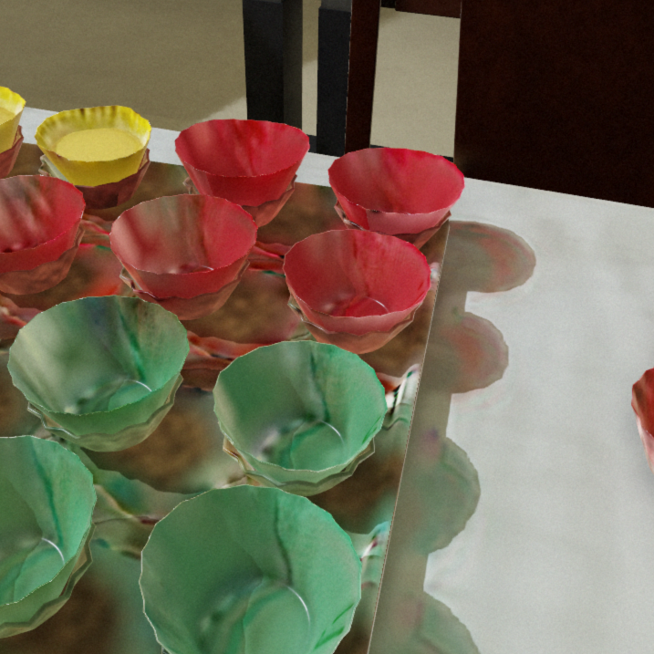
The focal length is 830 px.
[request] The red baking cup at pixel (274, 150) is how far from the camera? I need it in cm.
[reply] 29.2 cm
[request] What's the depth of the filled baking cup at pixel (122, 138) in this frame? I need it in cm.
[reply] 29.6 cm
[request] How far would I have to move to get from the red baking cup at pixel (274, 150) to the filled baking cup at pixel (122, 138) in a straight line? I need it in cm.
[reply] 5.5 cm
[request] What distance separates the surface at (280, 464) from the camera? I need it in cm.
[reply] 20.4 cm
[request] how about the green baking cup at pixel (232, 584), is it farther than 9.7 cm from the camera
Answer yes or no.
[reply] yes
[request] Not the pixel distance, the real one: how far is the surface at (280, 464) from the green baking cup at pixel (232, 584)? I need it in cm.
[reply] 3.5 cm
